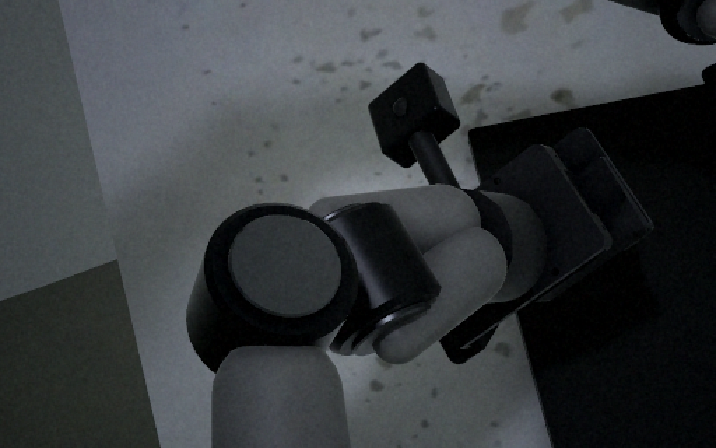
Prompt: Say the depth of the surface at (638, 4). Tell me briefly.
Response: Somewhere near 62.9 centimeters.

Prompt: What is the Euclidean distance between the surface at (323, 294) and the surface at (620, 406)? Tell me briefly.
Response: Around 27.1 centimeters.

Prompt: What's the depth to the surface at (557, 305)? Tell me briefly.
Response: Close to 71.8 centimeters.

